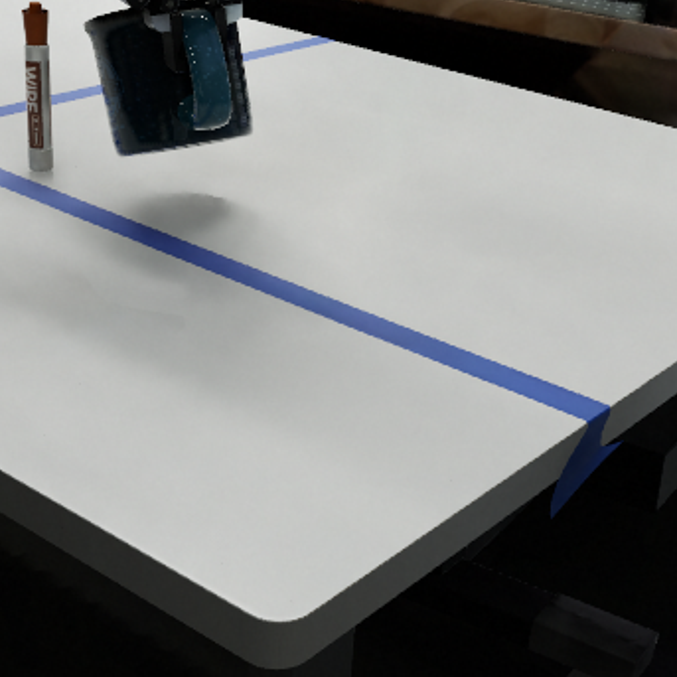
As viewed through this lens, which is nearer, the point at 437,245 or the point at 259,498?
the point at 259,498

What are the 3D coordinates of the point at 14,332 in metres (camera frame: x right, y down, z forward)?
(-0.180, -0.003, 0.786)

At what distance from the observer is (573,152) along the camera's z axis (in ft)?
3.738

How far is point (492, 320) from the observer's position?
834 millimetres

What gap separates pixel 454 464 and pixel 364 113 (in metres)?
0.587

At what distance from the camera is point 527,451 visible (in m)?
0.696

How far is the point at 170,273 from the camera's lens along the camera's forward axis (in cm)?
87.2

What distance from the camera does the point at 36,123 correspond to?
1.011 meters

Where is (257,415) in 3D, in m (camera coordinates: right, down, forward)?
(-0.041, 0.039, 0.714)

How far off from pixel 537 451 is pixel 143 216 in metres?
0.377

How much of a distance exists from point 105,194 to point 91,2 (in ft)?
1.989

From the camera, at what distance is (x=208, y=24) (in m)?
0.884

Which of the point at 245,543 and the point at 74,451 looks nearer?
the point at 245,543

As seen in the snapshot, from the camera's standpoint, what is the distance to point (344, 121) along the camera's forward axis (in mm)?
1184

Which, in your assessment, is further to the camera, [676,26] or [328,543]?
[676,26]

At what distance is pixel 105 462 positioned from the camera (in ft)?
2.182

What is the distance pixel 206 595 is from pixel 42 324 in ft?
0.881
